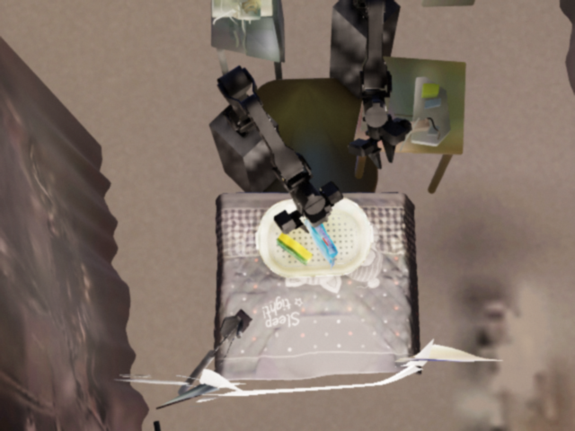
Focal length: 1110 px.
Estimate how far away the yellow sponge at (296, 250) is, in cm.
301.7
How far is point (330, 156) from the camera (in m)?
3.733
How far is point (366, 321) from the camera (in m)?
3.041
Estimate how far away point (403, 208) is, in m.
3.109
